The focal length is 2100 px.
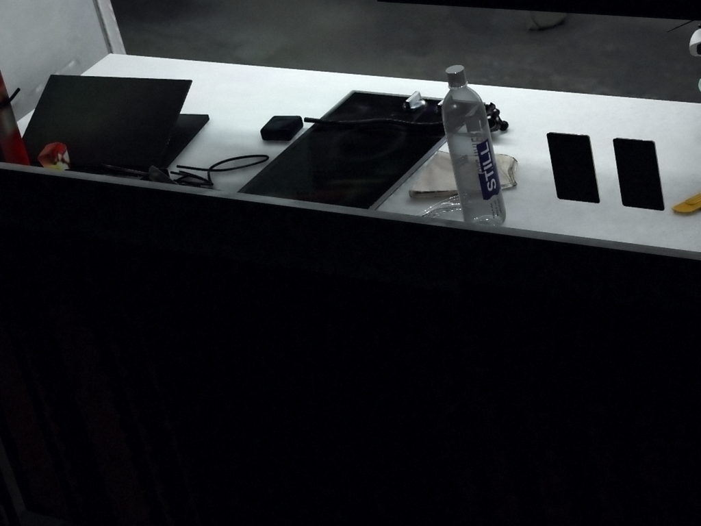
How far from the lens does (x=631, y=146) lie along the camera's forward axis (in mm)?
3087

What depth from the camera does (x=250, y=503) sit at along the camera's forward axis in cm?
420.1

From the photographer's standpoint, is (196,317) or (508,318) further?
(196,317)

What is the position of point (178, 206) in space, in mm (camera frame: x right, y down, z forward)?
(-303, -100, 3706)

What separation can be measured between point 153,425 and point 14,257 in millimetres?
422

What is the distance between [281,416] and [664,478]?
2.849ft

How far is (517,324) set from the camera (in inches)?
134.72

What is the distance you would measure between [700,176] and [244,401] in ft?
3.346

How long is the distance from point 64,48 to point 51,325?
2.511ft

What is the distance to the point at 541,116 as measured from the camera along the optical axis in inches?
152.08

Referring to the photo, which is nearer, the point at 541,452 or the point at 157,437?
the point at 541,452

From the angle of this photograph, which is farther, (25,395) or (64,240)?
(25,395)

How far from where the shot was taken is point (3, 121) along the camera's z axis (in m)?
3.991

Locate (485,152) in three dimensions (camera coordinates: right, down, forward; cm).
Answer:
(22.3, -18.2, 346.3)

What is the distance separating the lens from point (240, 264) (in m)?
3.908

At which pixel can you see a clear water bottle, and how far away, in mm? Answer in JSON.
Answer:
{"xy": [467, 169], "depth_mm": 3472}

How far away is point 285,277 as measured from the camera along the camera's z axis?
3830 millimetres

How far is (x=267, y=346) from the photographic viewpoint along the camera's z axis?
3916mm
